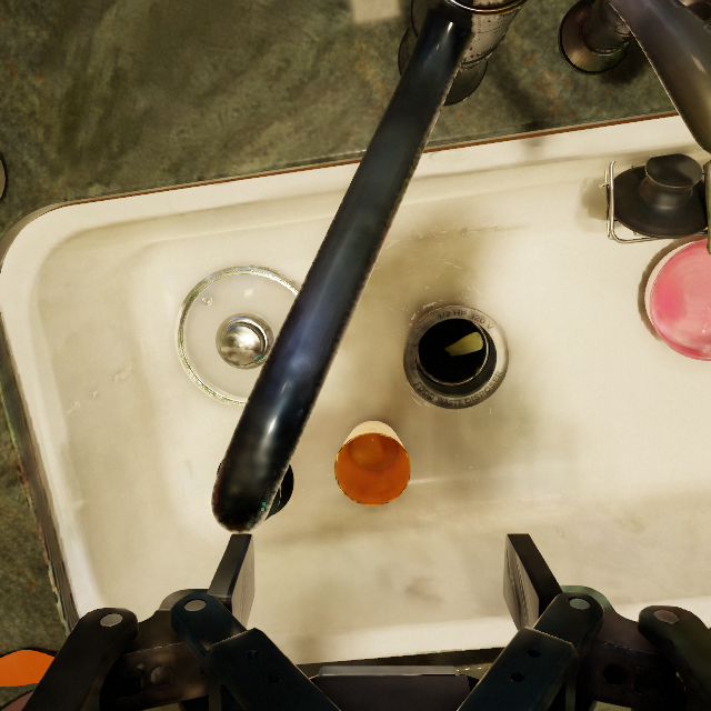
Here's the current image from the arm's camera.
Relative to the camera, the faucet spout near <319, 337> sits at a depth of 9 in.
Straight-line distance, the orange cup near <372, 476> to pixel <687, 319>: 15 in.
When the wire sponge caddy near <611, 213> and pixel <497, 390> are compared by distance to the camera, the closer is the wire sponge caddy near <611, 213>.
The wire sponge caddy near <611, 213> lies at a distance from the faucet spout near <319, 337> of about 15 in.
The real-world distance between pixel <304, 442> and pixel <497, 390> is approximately 9 in.
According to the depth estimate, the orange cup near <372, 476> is 28 in from the camera.
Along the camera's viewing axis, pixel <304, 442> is 29 in out.
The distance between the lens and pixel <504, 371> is 28 in.
